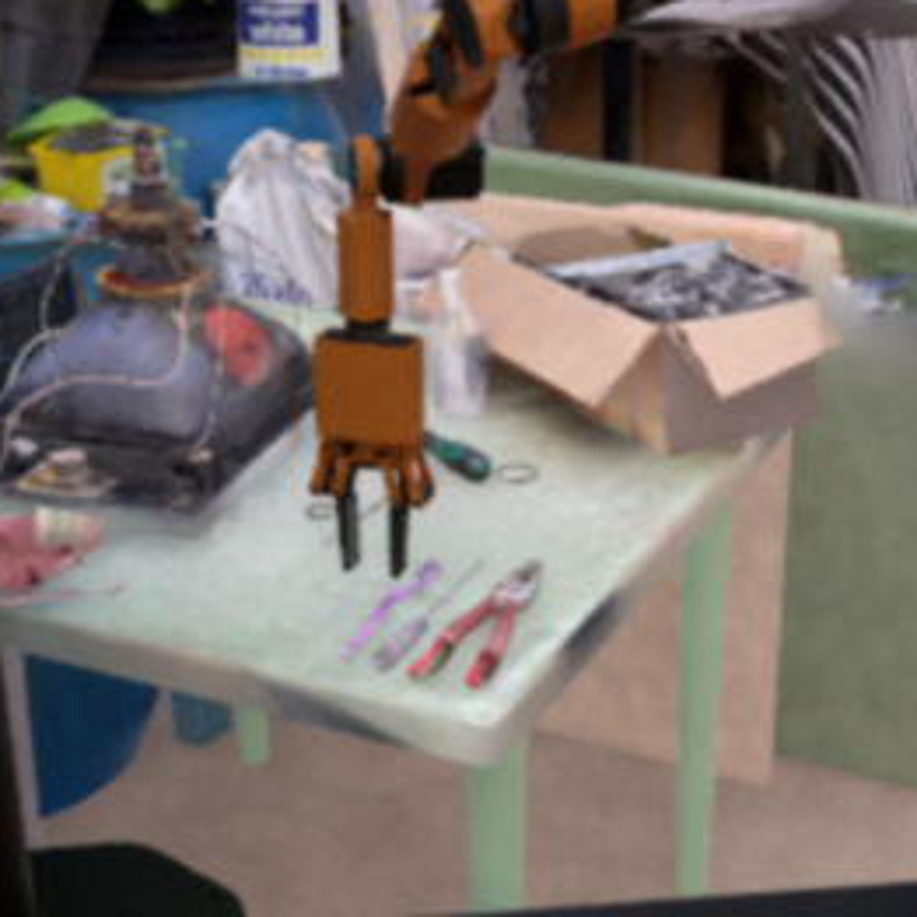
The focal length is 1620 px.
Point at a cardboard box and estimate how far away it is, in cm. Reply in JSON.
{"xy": [768, 362], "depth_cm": 164.5}
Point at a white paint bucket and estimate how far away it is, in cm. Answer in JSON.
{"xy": [306, 57], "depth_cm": 247.7}
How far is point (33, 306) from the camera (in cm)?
178.4
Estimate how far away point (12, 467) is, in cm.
161.6
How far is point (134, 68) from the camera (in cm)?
248.6
